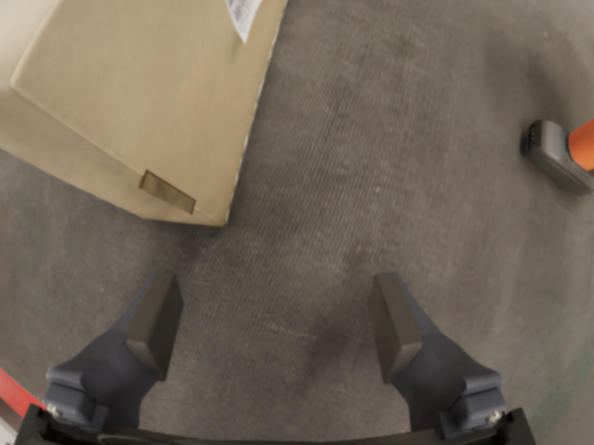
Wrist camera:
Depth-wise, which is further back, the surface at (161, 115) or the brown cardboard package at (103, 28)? The surface at (161, 115).
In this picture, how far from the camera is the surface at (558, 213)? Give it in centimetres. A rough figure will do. 19 centimetres.
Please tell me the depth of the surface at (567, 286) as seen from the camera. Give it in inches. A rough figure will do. 7 inches.
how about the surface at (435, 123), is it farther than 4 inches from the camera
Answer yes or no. Yes.
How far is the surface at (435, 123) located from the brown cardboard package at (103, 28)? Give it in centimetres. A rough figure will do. 21 centimetres.
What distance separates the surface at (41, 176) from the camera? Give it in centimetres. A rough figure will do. 18 centimetres.
